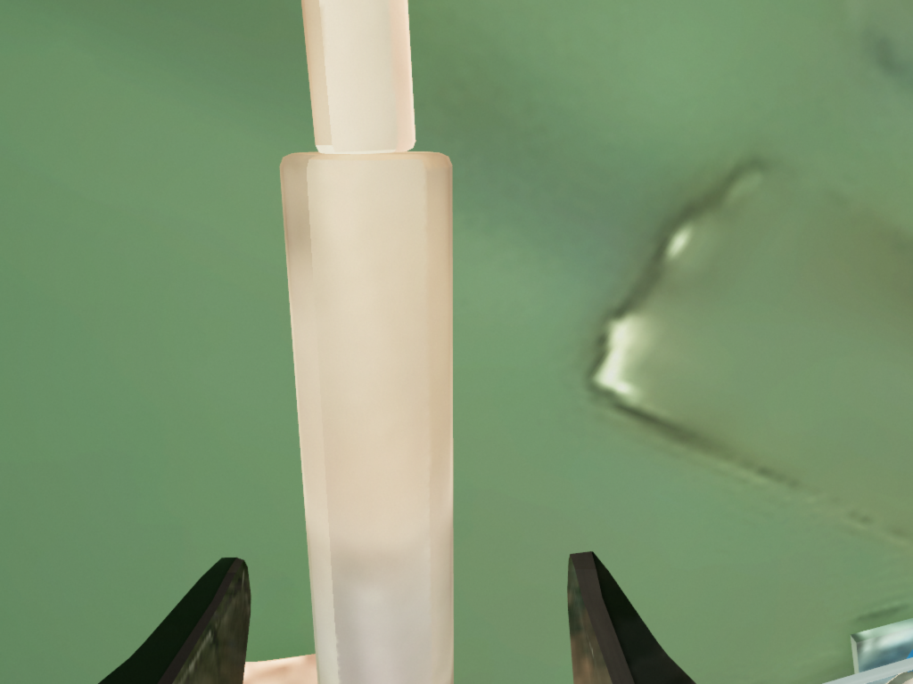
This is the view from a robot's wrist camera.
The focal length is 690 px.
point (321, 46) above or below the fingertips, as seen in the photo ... above
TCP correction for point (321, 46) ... 1.5 centimeters to the left / 10.2 centimeters up
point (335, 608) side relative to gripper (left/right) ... left
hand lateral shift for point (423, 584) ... 0.1 centimeters to the right
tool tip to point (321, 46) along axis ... 1.5 centimeters
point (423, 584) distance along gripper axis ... 1.3 centimeters
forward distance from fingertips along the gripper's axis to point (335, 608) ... 1.2 centimeters
